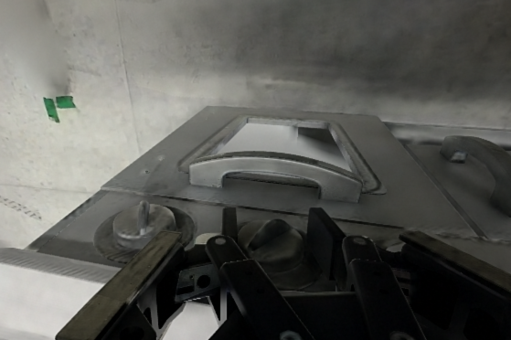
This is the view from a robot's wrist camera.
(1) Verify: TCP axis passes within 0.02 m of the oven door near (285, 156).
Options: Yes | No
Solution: No
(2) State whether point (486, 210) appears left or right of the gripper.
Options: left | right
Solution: right
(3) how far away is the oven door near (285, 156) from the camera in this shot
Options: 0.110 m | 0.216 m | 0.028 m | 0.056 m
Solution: 0.216 m
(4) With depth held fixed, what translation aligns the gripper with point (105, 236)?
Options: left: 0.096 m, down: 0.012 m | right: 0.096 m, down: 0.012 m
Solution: left: 0.096 m, down: 0.012 m
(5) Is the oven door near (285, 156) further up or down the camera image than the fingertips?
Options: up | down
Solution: up
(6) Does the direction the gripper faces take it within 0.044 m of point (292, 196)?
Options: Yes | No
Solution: Yes
